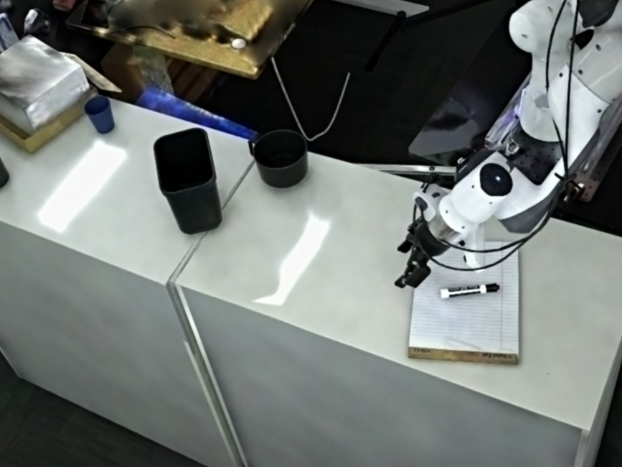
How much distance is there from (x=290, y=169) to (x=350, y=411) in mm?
571

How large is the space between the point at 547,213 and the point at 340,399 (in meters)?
0.655

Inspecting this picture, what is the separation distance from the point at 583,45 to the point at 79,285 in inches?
59.22

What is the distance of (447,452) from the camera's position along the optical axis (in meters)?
2.121

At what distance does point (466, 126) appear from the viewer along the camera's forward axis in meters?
2.475

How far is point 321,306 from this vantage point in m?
2.009

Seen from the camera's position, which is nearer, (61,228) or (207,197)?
(207,197)

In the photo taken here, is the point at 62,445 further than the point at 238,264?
Yes

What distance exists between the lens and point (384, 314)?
197.9 centimetres

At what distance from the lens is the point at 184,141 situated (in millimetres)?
2168

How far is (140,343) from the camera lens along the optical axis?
8.011 feet

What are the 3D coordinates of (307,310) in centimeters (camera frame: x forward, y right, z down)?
(200.5, -0.8, 16.3)

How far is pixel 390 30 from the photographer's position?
8.469 ft

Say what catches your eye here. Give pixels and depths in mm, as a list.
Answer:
- silvery-grey box (9, 87): 2383 mm
- blue cup (100, 119): 2371 mm
- shallow cardboard box (3, 123): 2487 mm
- black trash bin (194, 162): 2222 mm
- black cup (276, 171): 2158 mm

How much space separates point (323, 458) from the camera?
8.143ft

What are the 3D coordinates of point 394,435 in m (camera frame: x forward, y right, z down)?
(2.179, 0.190, 0.461)

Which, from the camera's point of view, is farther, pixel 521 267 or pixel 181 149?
pixel 181 149

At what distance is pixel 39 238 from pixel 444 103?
111.1 cm
